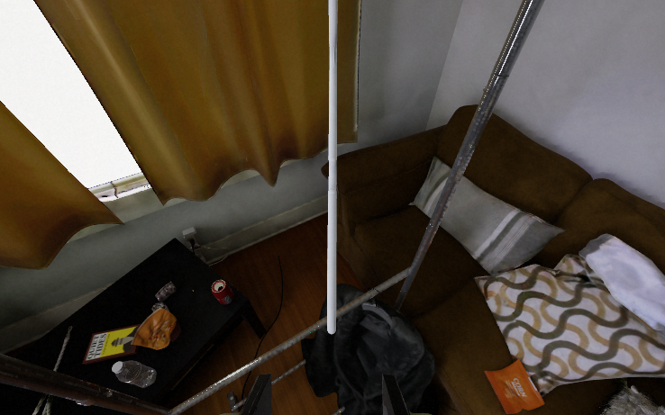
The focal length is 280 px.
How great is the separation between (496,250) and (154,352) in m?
1.463

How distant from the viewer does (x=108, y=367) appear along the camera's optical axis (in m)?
1.050

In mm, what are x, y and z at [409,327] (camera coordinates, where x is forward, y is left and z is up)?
(849, -236, -367)

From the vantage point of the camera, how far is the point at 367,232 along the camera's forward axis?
4.752 feet

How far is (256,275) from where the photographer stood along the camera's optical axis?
69.93 inches

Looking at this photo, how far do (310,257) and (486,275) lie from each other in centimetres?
104.4

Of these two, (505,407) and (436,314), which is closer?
(505,407)

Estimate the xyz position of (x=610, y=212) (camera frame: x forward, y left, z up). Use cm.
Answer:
(105.9, -107.6, -1.8)

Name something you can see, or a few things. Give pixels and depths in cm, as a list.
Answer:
- metal clothes rack (26, 371): 33.7 cm
- wavy patterned pillow (546, 304): 97.8 cm
- white cloth (660, 310): 85.7 cm
- grey striped pillow (510, 242): 118.0 cm
- orange packet (515, 383): 95.5 cm
- white coat hanger (331, 275): 19.8 cm

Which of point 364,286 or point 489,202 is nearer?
point 489,202

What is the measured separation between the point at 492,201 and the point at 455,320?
55.7cm

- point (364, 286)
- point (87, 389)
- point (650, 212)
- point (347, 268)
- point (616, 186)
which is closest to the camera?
point (87, 389)

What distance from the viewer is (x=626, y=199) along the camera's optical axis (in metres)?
1.049

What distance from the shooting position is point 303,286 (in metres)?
1.728

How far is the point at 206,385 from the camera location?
4.549 feet

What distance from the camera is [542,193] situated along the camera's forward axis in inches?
47.43

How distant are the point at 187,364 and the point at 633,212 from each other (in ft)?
5.758

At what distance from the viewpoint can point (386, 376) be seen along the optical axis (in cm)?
14.2
